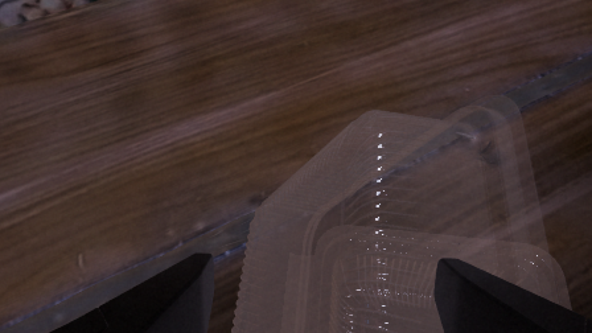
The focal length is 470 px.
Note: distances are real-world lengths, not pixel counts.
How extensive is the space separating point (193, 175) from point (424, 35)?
23.2 cm

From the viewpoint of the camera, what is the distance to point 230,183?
31.9cm

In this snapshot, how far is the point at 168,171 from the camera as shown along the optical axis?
323 millimetres

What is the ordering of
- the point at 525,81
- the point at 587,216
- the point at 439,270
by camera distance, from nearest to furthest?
the point at 439,270 < the point at 587,216 < the point at 525,81

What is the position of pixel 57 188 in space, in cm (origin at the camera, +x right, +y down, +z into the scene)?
(-16.3, 1.5, 31.3)

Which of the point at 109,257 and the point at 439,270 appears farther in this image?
the point at 109,257

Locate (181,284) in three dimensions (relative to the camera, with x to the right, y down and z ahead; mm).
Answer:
(-21, 21, 84)

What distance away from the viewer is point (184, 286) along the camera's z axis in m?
0.08

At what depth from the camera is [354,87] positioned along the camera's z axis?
0.37 m

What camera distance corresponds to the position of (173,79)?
369mm

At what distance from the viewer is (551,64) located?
0.39 meters

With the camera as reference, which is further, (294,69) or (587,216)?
(294,69)

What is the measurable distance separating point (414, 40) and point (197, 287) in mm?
358

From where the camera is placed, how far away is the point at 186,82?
0.37 meters

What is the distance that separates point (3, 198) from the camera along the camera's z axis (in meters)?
0.31

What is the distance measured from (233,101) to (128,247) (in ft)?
0.44

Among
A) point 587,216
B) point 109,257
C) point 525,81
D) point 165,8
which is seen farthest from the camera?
point 165,8

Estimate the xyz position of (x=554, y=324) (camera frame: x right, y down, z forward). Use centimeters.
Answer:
(3.9, 2.4, 7.1)

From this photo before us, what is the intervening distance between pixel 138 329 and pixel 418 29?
39.2 centimetres

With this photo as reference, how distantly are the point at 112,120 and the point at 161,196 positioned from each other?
79mm

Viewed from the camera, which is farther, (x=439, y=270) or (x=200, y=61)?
(x=200, y=61)

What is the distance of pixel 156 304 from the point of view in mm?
74

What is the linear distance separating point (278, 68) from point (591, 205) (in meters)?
0.25
